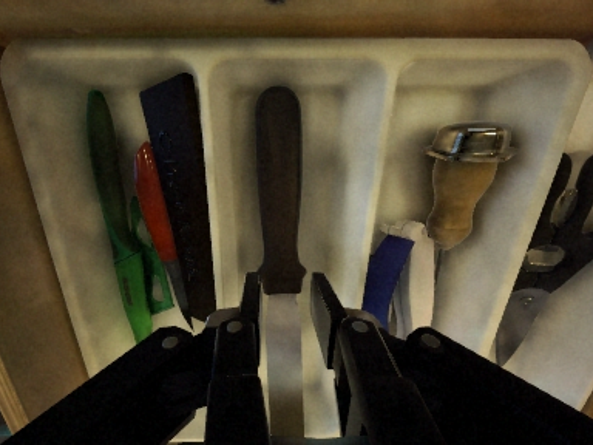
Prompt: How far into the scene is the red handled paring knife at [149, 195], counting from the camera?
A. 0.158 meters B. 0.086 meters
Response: A. 0.158 meters

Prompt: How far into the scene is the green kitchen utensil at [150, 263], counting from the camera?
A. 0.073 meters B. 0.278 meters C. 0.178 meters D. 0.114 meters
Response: C. 0.178 meters

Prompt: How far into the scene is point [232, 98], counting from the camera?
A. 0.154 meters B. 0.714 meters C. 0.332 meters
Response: A. 0.154 meters

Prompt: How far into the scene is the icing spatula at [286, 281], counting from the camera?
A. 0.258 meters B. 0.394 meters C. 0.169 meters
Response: C. 0.169 meters

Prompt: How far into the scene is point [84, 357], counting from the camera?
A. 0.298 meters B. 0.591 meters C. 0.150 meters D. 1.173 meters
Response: C. 0.150 meters

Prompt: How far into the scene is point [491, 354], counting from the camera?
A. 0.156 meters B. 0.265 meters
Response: B. 0.265 meters

